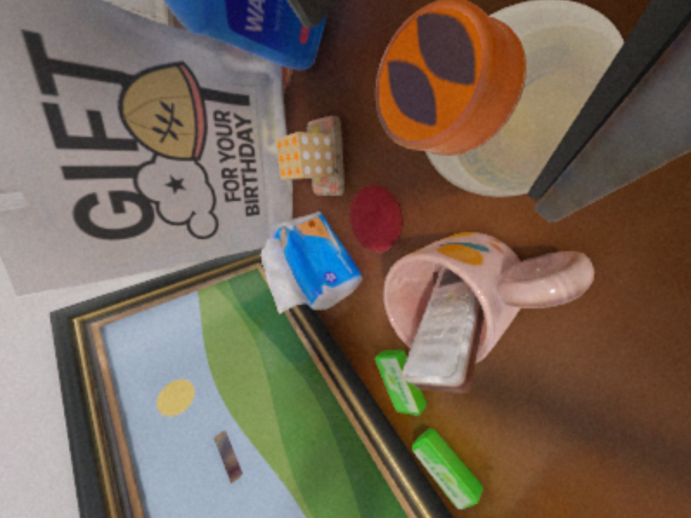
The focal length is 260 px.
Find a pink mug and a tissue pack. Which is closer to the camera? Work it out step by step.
Pink mug: pixel (546, 278), depth ≈ 16.2 cm
Tissue pack: pixel (302, 271), depth ≈ 36.4 cm
Comparison: 16.2 < 36.4
Closer to the camera: pink mug
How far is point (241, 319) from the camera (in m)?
0.47
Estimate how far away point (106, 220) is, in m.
0.33
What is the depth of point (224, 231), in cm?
42.2
